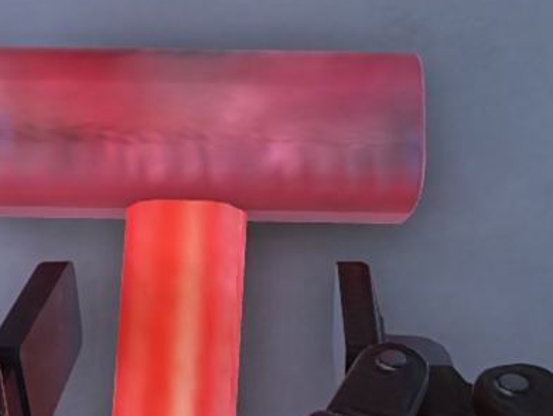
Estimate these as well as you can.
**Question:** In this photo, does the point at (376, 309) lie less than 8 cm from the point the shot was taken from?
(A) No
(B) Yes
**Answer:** (A)

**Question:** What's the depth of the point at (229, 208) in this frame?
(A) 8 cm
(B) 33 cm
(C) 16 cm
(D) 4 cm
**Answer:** (C)

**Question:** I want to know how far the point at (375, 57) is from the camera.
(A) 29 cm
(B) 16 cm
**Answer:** (B)

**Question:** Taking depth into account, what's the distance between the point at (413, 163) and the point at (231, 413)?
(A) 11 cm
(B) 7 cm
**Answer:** (B)

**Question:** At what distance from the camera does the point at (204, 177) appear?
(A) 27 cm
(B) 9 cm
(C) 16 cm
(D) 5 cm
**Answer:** (C)

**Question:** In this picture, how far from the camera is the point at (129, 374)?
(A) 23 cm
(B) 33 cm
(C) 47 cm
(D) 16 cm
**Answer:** (D)

